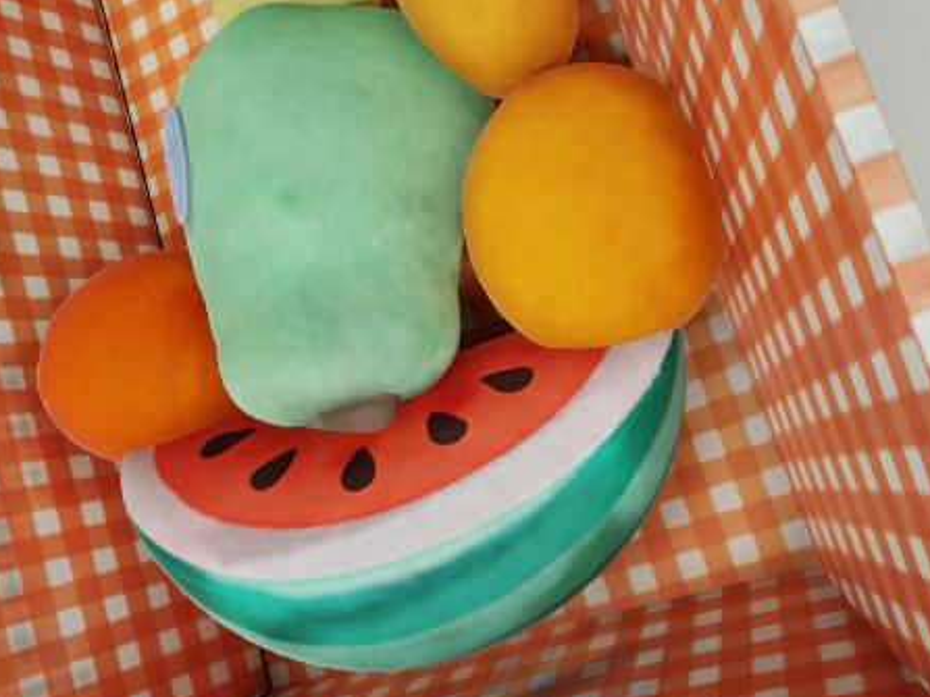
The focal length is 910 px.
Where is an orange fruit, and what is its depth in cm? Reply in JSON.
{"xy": [639, 234], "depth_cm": 14.6}
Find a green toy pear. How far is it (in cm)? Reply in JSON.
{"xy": [333, 315], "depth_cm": 15.4}
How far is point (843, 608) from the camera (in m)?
0.16
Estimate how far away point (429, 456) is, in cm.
15.1
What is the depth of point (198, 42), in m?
0.24
